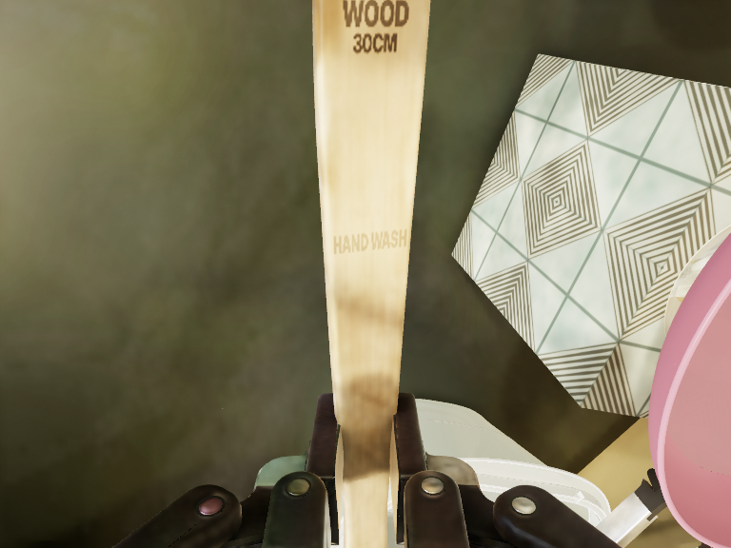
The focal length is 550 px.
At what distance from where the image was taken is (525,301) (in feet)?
0.772

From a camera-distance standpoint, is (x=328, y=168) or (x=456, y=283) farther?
(x=456, y=283)

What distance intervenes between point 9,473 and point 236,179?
0.210 m

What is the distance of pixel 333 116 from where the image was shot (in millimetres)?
110

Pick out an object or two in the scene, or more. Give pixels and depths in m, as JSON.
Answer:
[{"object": "wooden spoon", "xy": [362, 305], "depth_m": 0.132}]

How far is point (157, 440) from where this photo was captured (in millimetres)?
318

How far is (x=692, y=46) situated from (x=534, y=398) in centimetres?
22.5

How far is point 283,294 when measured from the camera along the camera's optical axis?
11.60 inches

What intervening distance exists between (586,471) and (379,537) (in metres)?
0.321

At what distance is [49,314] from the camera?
10.66 inches

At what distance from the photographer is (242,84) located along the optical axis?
9.62 inches

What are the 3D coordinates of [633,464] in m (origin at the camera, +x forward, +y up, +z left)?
(0.410, -0.142, -0.199)

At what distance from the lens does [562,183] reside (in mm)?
230

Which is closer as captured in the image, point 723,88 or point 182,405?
point 723,88

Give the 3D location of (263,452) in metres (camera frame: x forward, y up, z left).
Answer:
(0.339, -0.110, 0.063)

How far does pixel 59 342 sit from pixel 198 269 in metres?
0.079

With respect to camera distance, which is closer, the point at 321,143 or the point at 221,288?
the point at 321,143

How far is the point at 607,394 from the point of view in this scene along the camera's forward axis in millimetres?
194
